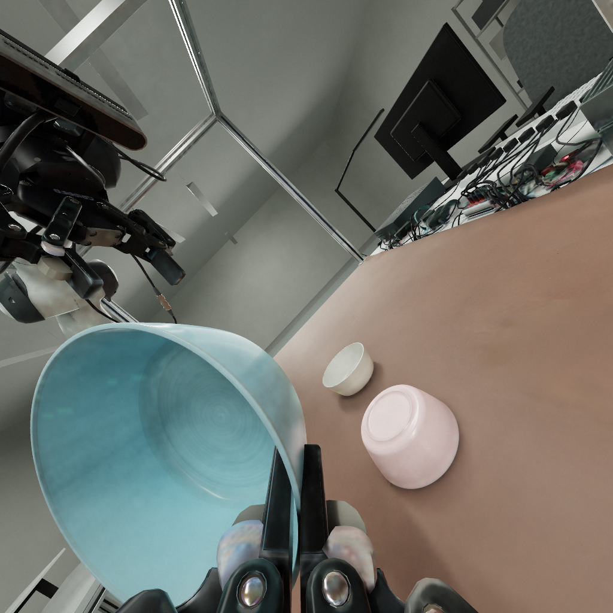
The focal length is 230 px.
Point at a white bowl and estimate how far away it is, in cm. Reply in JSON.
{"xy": [348, 369], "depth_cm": 55.1}
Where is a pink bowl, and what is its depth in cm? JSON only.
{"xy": [419, 445], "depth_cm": 24.6}
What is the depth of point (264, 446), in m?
0.121
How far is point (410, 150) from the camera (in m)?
1.193
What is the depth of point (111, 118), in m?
0.218
